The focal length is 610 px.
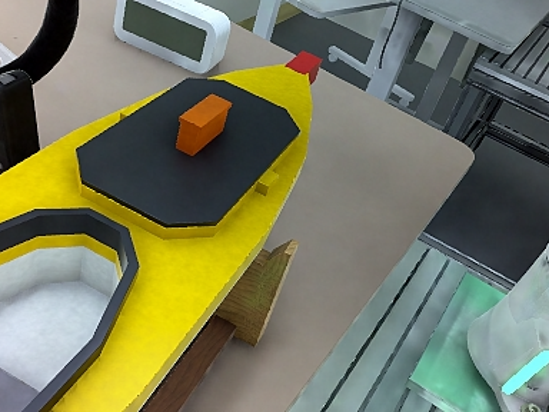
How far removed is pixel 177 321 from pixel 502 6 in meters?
1.691

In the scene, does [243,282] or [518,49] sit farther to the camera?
[518,49]

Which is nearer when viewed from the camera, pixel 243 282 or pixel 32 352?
pixel 32 352

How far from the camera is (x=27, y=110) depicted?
1.181 ft

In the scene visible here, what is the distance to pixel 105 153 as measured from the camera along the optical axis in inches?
13.57

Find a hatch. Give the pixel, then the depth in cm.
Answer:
[229,128], 40.1 cm

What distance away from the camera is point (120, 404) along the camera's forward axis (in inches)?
9.54

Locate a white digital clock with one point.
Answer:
(203,46)

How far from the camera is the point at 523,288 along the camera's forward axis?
62.7 cm

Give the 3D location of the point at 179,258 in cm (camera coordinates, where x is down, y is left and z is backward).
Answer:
(2.7, 4.9, -31.3)

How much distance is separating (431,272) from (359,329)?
0.547 feet

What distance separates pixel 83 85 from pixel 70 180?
366 millimetres

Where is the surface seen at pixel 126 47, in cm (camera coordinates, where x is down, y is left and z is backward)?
(-19.8, 18.5, -76.2)

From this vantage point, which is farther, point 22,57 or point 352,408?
point 352,408

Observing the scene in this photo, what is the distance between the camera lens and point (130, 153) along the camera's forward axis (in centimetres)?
35.1

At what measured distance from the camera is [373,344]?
0.684 m

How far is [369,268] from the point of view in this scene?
1.835ft

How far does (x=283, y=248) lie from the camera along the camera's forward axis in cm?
40.2

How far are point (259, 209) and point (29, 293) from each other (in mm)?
135
